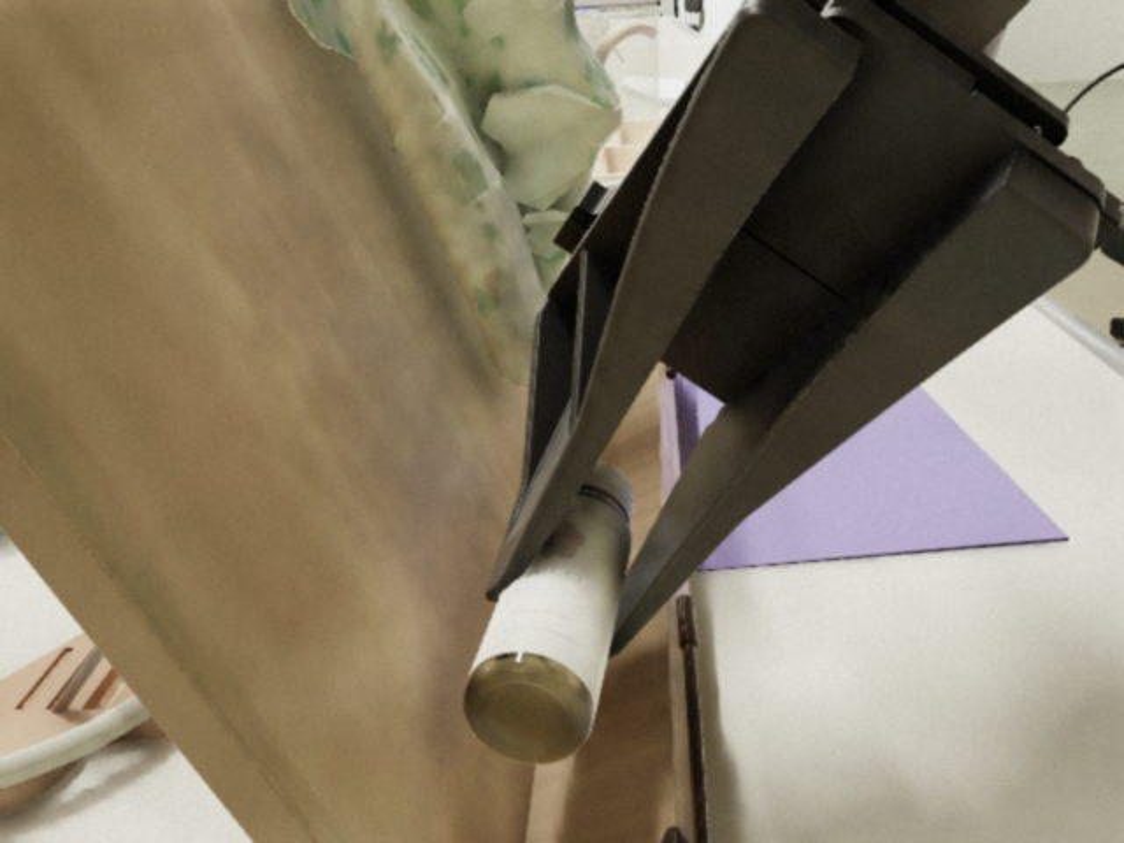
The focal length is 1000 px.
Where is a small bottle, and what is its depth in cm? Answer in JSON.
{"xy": [552, 706], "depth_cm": 17.5}
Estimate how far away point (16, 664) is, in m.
0.315
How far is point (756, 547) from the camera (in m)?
0.351
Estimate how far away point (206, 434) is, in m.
0.157
